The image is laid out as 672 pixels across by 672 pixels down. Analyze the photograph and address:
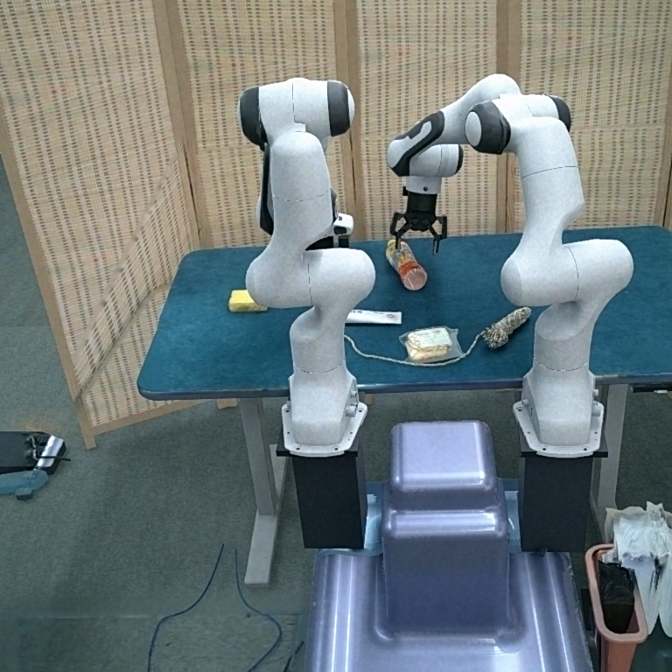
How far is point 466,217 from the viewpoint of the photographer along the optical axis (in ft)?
9.57

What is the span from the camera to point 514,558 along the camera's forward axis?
6.953 ft

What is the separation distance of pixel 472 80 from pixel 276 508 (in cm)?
139.0

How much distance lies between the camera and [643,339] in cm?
218.9

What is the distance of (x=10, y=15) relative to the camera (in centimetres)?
245.8

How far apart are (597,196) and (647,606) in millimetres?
1252

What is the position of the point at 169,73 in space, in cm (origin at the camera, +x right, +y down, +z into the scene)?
(-48.1, -75.9, 269.2)

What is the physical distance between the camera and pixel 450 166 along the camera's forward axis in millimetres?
2227

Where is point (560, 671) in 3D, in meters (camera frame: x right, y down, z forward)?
(0.446, 0.667, 1.855)

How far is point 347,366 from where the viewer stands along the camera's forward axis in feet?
7.20

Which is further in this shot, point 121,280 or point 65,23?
point 121,280

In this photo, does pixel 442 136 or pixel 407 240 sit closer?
pixel 442 136

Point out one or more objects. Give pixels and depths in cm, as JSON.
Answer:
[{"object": "white toothpaste tube", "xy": [382, 317], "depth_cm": 233.5}, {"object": "coiled rope", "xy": [506, 324], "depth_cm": 221.7}, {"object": "drink bottle", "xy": [404, 267], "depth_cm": 245.4}]

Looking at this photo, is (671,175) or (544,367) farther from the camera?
(671,175)

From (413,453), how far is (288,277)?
431 millimetres

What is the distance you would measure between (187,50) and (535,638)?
1.82m

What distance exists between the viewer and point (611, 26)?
102.70 inches

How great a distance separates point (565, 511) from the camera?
6.701 feet
